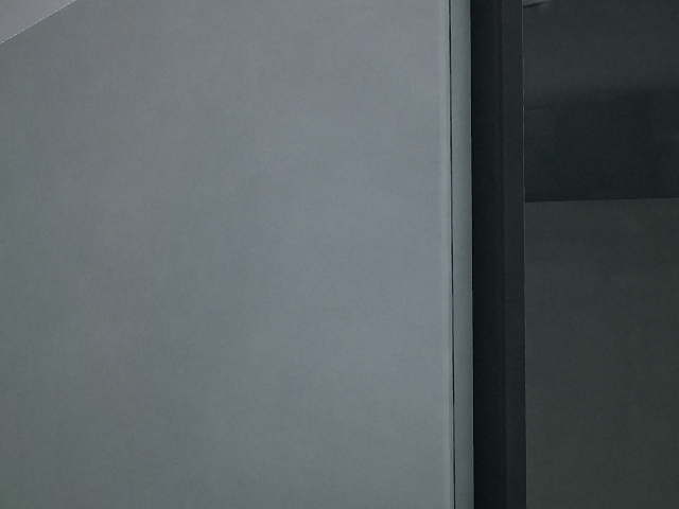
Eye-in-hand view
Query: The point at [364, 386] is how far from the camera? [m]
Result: 0.083 m
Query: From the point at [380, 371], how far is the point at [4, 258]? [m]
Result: 0.138 m
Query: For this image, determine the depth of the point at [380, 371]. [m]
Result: 0.081 m
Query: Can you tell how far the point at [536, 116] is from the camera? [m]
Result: 0.319 m
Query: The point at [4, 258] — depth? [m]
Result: 0.173 m
